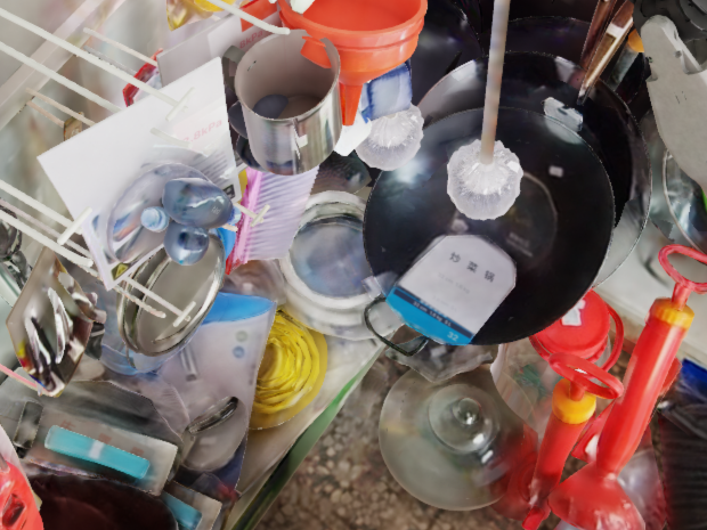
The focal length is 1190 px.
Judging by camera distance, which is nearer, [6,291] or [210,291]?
[6,291]

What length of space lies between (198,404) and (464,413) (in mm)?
383

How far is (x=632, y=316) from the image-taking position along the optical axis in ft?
5.80

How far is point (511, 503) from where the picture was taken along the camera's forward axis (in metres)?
1.74

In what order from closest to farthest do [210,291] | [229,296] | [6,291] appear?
[6,291], [210,291], [229,296]

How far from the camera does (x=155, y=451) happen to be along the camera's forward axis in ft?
4.66

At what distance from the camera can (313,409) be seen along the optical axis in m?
1.63

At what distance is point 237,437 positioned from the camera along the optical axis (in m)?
1.50

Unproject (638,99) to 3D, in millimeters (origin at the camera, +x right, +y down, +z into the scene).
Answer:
(400, -233, 1683)

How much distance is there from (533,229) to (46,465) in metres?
0.72

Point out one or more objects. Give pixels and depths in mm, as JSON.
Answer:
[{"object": "red pump plunger", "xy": [609, 437], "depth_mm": 1645}, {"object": "steel mug", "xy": [293, 151], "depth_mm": 896}, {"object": "green handled brush", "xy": [490, 181], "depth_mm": 1397}]

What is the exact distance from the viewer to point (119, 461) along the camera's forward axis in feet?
4.53

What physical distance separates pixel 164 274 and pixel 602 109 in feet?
2.07

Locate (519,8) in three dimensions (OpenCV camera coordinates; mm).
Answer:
(248, -384, 1787)

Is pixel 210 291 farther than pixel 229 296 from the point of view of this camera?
No

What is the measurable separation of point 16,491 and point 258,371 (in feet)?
2.39

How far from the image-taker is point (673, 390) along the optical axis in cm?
175.5

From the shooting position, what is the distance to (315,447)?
5.897 feet
